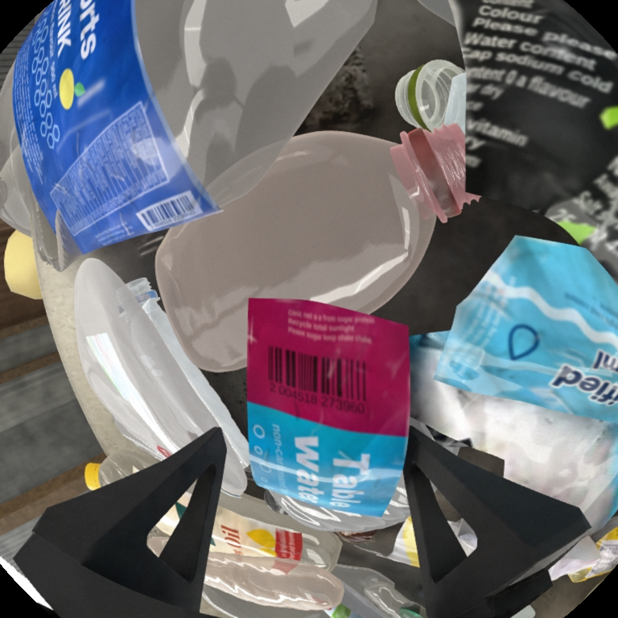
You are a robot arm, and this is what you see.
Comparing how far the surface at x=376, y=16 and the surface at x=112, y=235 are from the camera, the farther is the surface at x=112, y=235.
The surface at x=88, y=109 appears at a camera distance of 5.8 cm.
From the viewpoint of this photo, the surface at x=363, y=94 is 10.3 cm away.
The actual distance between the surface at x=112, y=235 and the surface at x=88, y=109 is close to 7.9 cm.
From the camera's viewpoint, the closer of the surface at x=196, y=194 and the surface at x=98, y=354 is the surface at x=196, y=194.
